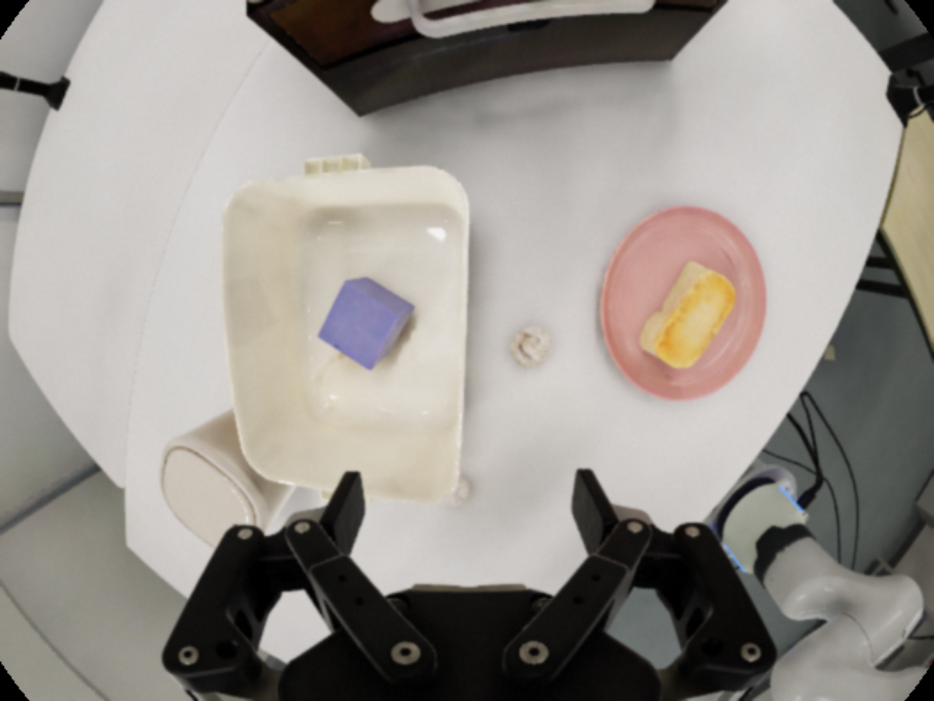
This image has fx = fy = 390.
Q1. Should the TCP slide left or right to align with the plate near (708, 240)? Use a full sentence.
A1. Relative to the end effector, the plate falls on the right.

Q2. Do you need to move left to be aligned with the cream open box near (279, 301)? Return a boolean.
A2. True

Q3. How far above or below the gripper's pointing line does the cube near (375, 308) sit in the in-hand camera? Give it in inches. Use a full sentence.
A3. From the hand camera's perspective, the cube near (375, 308) is offset from the gripper centerline by 2.0 inches up.

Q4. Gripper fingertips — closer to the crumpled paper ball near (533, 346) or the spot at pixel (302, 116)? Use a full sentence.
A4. Of the spot at pixel (302, 116) and the crumpled paper ball near (533, 346), the fingertips are closer to the crumpled paper ball near (533, 346).

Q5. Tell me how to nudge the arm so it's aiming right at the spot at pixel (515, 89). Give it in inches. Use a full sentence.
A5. The sideways and vertical offset from the gripper's axis to the spot at pixel (515, 89) is 1.9 inches to the right and 10.5 inches up.

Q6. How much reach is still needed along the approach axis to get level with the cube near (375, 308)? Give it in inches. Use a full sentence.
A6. The forward offset of the cube near (375, 308) from the gripper's fingertips along the gripper's axis is 6.9 inches.

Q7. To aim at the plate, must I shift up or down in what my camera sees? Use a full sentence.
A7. Pointing the TCP at the plate means moving it in the image up.

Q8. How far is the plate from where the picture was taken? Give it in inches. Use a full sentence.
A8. The plate lies at roughly 13.2 inches from the camera.

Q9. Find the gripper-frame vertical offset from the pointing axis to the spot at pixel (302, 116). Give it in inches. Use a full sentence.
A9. In the gripper's own frame, the vertical correction needed to align with the spot at pixel (302, 116) is 10.2 inches up.

